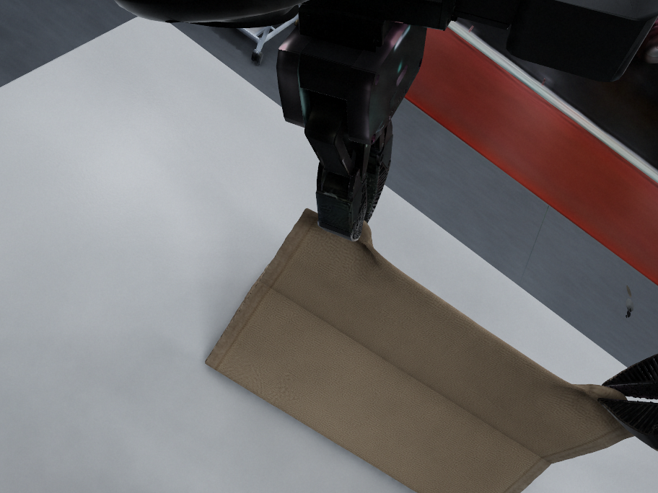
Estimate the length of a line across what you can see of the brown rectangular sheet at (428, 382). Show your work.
True span ≈ 33.8 cm
Edges: (259, 276), (556, 462)
Span in the image = sqrt((556 - 259)^2 + (462 - 276)^2) = 350 px
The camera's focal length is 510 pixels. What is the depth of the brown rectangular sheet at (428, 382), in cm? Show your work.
Distance from the camera = focal length * true span / span in the image = 510 * 33.8 / 350 = 49.3 cm
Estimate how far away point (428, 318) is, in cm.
42.8
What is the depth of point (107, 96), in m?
0.642
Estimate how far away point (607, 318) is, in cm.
206.0
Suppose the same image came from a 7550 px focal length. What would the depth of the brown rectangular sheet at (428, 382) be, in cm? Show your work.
Distance from the camera = focal length * true span / span in the image = 7550 * 33.8 / 350 = 729.1 cm
